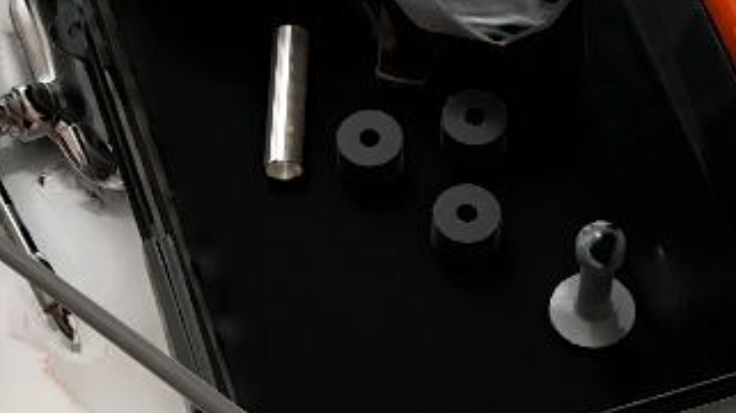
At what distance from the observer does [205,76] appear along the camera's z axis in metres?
0.964

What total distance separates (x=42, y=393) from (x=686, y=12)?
0.966ft

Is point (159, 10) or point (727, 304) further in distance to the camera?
point (159, 10)

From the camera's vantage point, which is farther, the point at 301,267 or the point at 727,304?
the point at 301,267

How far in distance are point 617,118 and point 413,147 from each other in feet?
0.323

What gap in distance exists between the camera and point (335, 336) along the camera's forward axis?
90.1 cm

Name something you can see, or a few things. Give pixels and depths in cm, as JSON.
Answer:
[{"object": "silver metal tube", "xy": [292, 63], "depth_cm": 94.9}]

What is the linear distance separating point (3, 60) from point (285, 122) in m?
0.133

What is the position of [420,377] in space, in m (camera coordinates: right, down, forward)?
(0.021, 0.068, 0.892)

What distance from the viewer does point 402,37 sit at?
0.953 m

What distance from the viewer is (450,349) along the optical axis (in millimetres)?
898

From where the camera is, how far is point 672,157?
2.755 ft

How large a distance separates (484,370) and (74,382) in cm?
16.4

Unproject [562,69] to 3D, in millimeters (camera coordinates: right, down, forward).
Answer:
(80, -56, 937)

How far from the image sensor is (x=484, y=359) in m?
0.896

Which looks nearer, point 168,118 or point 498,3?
point 498,3

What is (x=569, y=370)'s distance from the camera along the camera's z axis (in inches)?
35.15

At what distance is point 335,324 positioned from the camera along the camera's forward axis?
90.4 cm
